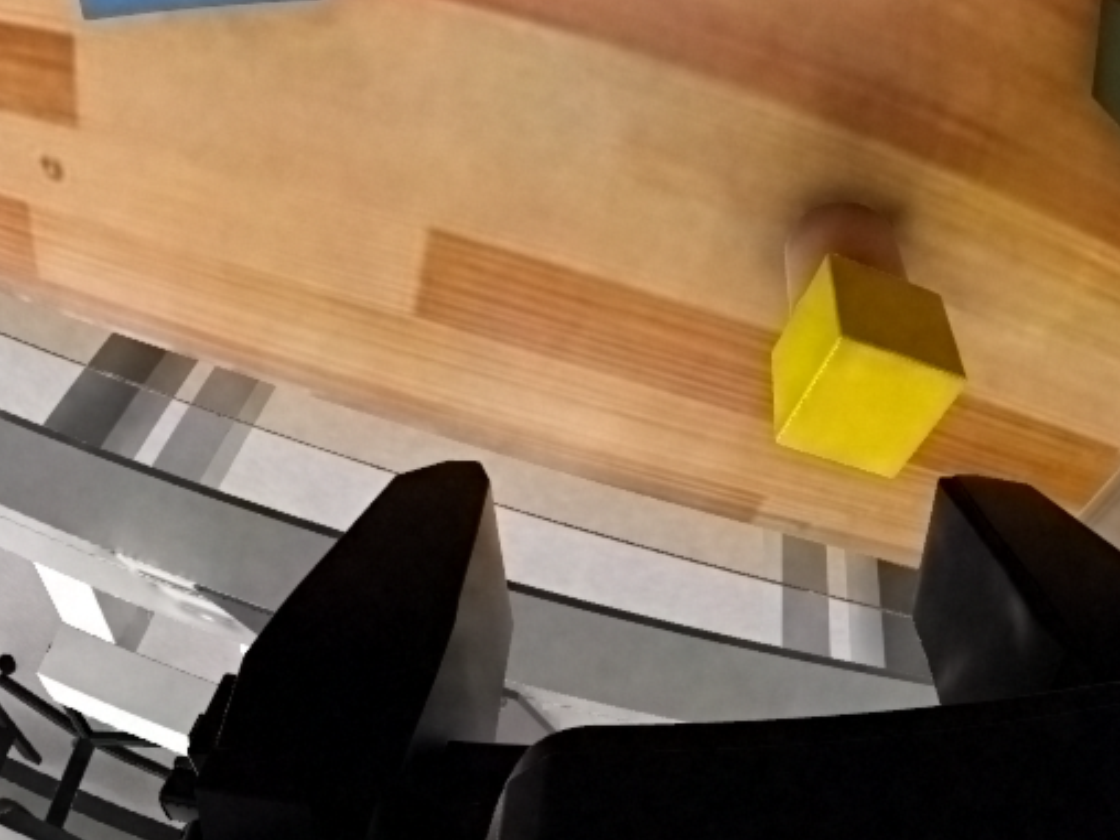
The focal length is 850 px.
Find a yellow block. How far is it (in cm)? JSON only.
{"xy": [874, 345], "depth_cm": 14.8}
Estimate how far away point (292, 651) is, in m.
0.07
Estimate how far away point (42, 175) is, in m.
0.20
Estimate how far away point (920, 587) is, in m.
0.10
